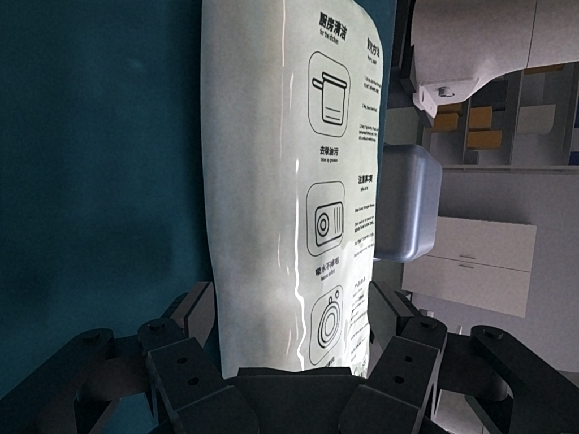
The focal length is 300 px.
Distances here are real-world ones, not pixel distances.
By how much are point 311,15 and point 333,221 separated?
0.096m

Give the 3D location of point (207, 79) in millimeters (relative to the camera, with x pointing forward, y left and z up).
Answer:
(141, 38, 64)

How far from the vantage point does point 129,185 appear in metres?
0.134

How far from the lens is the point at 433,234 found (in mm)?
632

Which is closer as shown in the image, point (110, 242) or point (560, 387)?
point (560, 387)

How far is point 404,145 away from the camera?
52.1 cm

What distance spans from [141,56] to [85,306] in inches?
4.32

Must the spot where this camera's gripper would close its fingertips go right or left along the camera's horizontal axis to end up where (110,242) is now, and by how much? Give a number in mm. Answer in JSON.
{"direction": "left", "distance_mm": 78}

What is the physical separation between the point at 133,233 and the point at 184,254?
31 millimetres

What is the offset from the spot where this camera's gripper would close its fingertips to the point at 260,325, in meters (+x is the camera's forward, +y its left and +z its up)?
(0.004, 0.016, -0.015)

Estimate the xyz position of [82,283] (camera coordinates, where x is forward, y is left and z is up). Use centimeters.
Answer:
(12.3, 8.4, -2.7)

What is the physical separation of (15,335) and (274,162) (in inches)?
4.52

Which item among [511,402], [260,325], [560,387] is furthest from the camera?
[260,325]

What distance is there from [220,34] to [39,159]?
88 mm

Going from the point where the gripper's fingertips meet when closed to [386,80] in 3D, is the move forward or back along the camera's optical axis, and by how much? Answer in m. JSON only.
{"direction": "forward", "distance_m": 0.239}

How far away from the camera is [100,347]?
90 millimetres

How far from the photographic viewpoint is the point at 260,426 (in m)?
0.064

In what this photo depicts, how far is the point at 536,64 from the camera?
0.408m

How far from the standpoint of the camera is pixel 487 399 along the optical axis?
9.5cm

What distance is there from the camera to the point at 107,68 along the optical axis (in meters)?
0.122

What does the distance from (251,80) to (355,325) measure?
0.168 metres

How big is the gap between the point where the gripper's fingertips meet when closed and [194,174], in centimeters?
8.2

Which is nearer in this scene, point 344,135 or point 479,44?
point 344,135

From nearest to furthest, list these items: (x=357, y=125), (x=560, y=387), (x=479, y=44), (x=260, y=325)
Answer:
(x=560, y=387)
(x=260, y=325)
(x=357, y=125)
(x=479, y=44)

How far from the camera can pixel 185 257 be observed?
16.3 cm

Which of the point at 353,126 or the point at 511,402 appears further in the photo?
the point at 353,126

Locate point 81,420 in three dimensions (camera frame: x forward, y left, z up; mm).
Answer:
(88, 60, -59)
